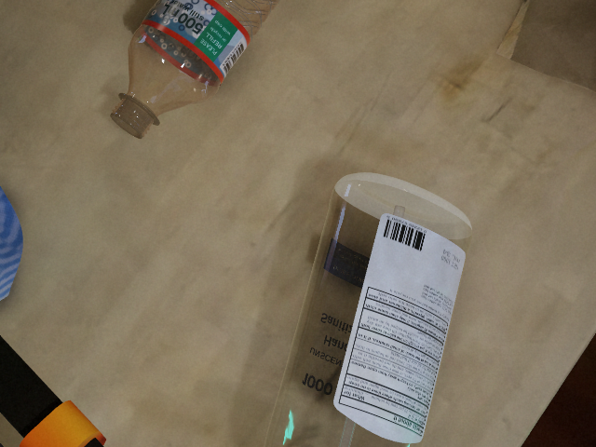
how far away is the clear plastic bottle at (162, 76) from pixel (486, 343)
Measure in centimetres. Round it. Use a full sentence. The Euclidean distance from pixel (486, 343) to the clear plastic bottle at (162, 76) measures 26 centimeters.
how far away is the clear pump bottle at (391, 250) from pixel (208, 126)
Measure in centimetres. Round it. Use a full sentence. The Euclidean distance from pixel (208, 126) to the clear pump bottle at (391, 250) measures 18 centimeters.
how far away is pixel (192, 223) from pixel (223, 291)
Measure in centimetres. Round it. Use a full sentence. The Euclidean distance from pixel (223, 291) to pixel (192, 223) measures 5 centimeters.
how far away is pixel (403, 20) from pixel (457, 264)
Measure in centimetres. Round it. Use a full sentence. The Euclidean distance from pixel (457, 264) to pixel (403, 20) measures 19 centimeters.
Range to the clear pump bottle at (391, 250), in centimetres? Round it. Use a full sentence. The clear pump bottle at (391, 250) has a depth from the camera of 88 centimeters.
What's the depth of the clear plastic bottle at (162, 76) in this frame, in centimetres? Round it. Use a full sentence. Looking through the camera, the clear plastic bottle at (162, 76) is about 94 centimeters away.
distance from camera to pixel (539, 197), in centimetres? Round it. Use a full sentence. The distance from the camera to pixel (539, 197) is 97 centimeters.
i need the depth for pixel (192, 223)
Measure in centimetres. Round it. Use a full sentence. Seen from the camera, pixel (192, 223) lies at a depth of 97 centimeters.
